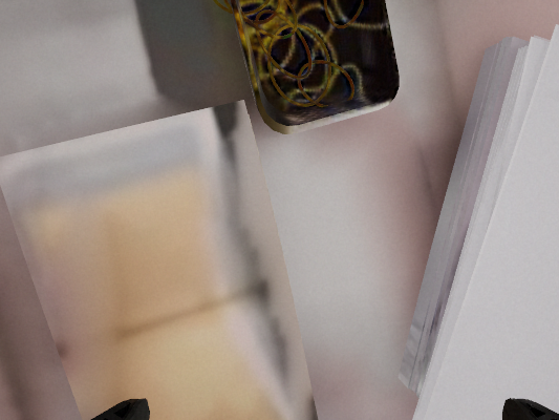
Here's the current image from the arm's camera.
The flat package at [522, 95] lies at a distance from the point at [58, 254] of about 196mm.
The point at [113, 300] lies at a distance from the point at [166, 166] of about 54mm.
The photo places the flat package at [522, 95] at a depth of 198mm.
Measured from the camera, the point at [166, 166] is 181mm away.
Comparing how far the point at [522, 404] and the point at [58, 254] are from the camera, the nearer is the point at [522, 404].
